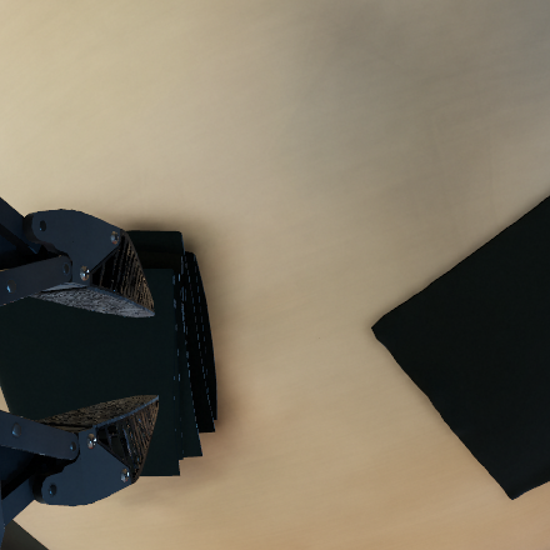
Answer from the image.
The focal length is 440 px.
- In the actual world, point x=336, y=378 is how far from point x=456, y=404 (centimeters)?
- 11.0 cm
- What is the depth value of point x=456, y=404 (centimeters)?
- 33.6 cm
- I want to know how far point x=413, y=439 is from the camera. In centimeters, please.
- 36.1 cm
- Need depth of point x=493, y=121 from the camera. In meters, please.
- 0.245 m
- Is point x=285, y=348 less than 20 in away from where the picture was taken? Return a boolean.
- true
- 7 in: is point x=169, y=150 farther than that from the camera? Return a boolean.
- true
